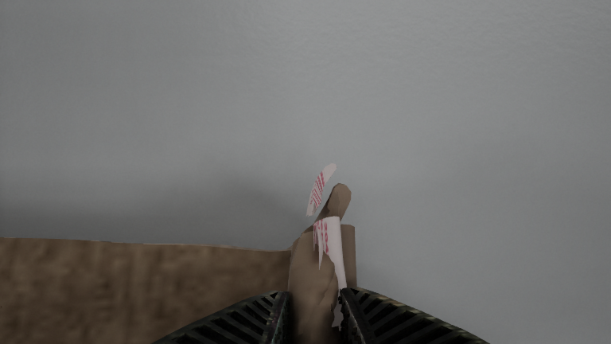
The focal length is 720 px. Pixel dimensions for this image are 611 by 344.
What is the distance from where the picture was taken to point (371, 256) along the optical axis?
223 mm

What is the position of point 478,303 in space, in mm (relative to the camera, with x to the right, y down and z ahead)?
(52, 40, 218)

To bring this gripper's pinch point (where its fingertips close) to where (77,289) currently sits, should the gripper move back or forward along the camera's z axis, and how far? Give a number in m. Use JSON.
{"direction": "forward", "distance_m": 0.021}

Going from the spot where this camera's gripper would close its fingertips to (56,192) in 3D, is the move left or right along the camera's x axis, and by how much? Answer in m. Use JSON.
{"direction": "left", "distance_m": 0.081}

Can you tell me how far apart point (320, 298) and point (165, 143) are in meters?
0.119

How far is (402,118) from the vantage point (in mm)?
238

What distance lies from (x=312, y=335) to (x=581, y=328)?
0.120 metres

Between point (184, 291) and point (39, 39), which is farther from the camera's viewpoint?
point (39, 39)

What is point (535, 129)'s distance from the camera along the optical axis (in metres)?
0.237

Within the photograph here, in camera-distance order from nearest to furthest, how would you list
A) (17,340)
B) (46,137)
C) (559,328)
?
(17,340) → (559,328) → (46,137)

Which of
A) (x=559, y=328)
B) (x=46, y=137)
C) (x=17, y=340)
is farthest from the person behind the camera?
(x=46, y=137)

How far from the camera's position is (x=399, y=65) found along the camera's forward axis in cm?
24.5

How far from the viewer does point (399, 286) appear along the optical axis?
220 millimetres

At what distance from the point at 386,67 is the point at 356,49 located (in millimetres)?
12

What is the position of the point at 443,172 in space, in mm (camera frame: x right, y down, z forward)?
(44, 0, 232)

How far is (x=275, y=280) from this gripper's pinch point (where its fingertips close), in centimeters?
1.8

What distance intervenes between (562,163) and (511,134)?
0.061 ft

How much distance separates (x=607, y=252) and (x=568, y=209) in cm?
1.7

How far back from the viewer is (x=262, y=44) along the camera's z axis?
9.74 inches

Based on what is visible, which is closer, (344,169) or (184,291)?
(184,291)

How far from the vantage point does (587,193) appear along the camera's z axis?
230 millimetres

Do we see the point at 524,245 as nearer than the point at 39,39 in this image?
Yes

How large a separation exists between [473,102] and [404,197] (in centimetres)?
4.1

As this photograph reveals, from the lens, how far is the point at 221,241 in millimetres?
224

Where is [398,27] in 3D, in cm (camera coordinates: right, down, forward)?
(3.2, -5.0, 25.0)

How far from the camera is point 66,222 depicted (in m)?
0.226

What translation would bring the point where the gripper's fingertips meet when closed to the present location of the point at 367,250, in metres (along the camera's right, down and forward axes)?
(0.017, -0.003, 0.082)
